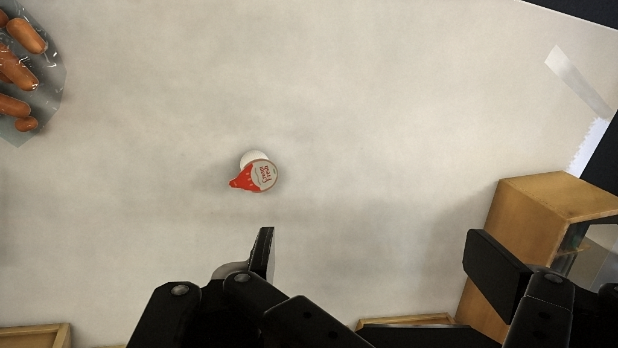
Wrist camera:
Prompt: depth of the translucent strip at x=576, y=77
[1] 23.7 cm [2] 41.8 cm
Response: [2] 41.8 cm

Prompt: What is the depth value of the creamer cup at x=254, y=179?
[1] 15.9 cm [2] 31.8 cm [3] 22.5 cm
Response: [2] 31.8 cm

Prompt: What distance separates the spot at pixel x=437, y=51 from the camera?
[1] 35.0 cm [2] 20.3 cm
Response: [1] 35.0 cm

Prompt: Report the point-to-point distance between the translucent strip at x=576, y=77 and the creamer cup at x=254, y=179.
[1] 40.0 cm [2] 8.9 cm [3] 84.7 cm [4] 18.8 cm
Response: [1] 40.0 cm

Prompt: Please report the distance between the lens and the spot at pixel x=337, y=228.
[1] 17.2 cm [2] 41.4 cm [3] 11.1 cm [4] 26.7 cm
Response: [2] 41.4 cm

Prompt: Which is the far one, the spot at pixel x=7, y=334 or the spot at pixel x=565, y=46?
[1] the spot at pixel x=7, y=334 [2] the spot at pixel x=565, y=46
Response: [2] the spot at pixel x=565, y=46

